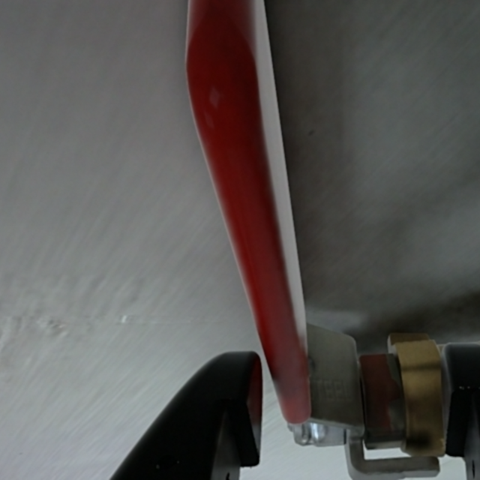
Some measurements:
distance from fingertips to the surface at (277, 431) (cm) = 8
